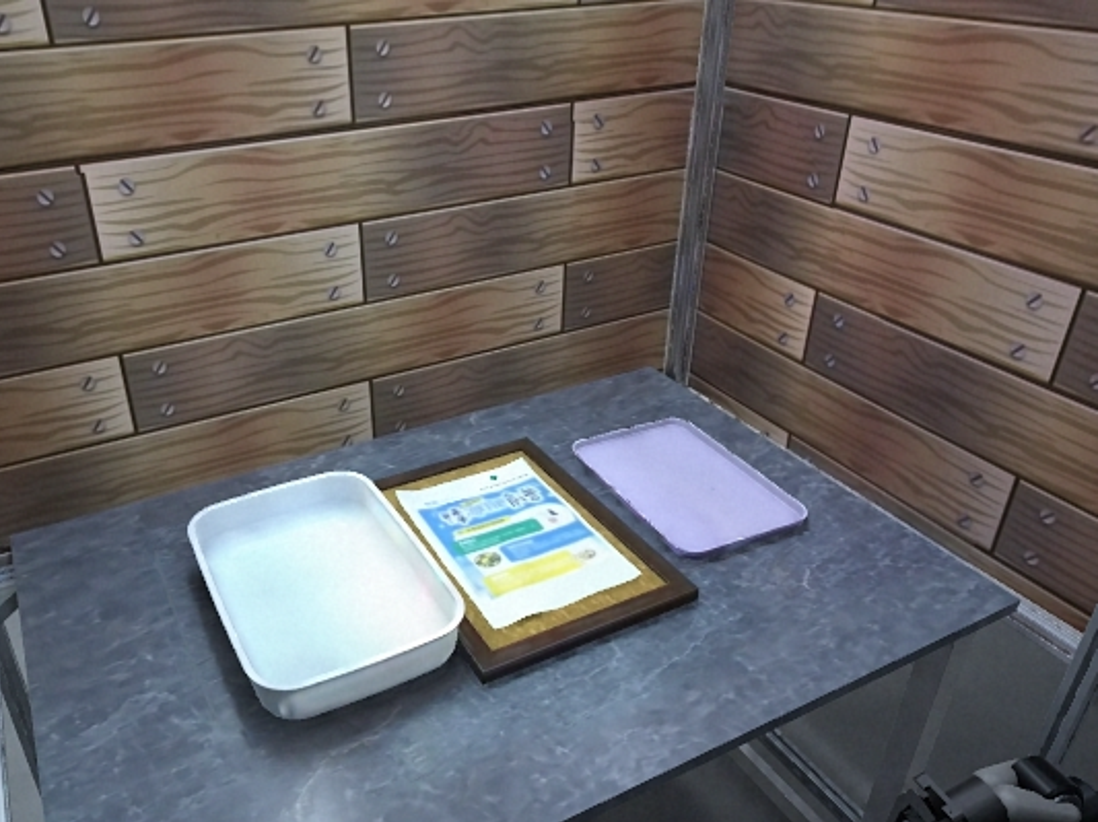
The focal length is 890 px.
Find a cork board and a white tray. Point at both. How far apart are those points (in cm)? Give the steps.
Cork board: at (594, 610), depth: about 106.1 cm
White tray: at (369, 590), depth: about 111.2 cm
Offset across the image: about 27.2 cm
Depth offset = 111.2 - 106.1 = 5.1 cm
Total distance = sqrt(offset across the image^2 + depth offset^2) = sqrt(27.2^2 + 5.1^2) = 27.7 cm
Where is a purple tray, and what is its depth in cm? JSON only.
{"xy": [695, 516], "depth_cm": 123.7}
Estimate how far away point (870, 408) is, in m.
1.302
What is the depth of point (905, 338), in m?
1.219
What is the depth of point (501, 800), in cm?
85.8
